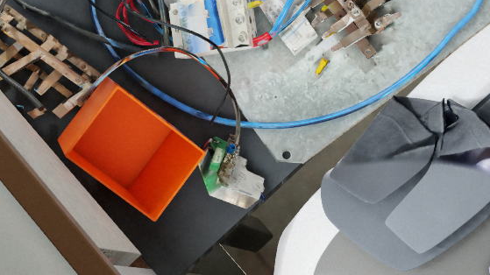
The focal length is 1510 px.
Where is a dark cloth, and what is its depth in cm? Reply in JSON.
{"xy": [407, 200], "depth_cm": 136.8}
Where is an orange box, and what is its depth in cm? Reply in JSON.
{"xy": [97, 144], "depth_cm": 156.5}
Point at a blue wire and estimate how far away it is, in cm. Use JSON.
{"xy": [460, 25], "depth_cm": 155.0}
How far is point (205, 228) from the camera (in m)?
1.554
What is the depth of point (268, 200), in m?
2.364
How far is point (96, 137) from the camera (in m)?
1.564
